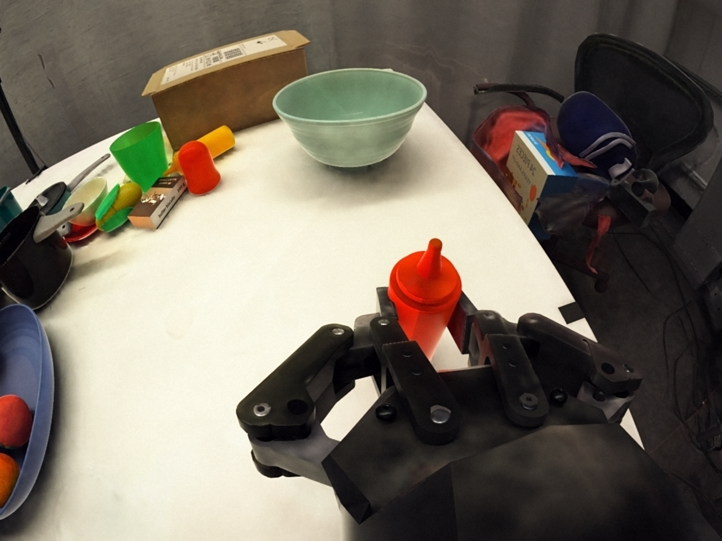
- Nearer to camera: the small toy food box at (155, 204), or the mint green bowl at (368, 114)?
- The closer one is the small toy food box.
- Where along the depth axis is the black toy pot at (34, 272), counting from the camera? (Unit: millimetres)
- The camera is 237 millimetres from the black toy pot at (34, 272).
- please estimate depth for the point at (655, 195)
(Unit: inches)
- Maybe 25.4 inches.
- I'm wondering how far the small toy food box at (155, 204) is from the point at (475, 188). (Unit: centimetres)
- That's roughly 36.7 centimetres.
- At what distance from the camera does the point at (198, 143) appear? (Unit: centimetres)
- The camera is 32.7 centimetres from the point at (198, 143).
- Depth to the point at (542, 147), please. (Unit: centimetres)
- Its depth is about 60.1 centimetres.
